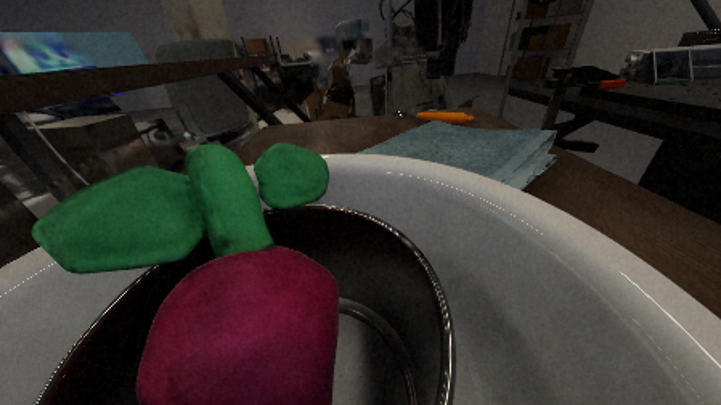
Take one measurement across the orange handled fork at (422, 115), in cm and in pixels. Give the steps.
Actual size ≈ 14.8 cm
Opposite edges: (393, 114), (472, 118)
Apparent size = √((472 − 393)² + (118 − 114)²) = 79 px
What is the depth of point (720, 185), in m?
0.270
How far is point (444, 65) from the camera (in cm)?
40.5
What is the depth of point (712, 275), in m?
0.138
